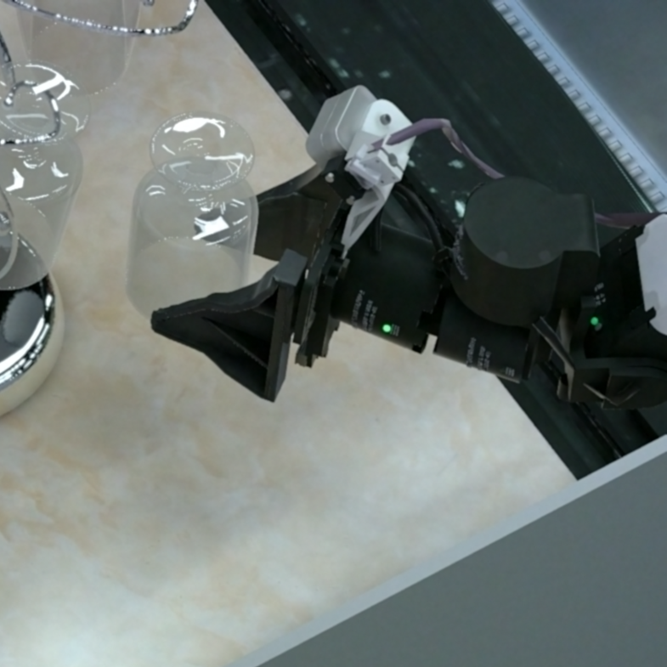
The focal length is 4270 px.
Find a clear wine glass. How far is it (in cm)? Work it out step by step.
Position in the image: (181, 245)
Edges: (131, 211), (256, 224)
Apparent span = √((256 − 131)² + (224 − 211)²) = 126 px
Real span ≈ 6.8 cm
Depth = focal length × real span / apparent span = 4270 × 6.8 / 126 = 230.4 cm
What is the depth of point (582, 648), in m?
1.450
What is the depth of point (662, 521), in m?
1.398
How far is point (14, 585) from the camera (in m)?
2.390
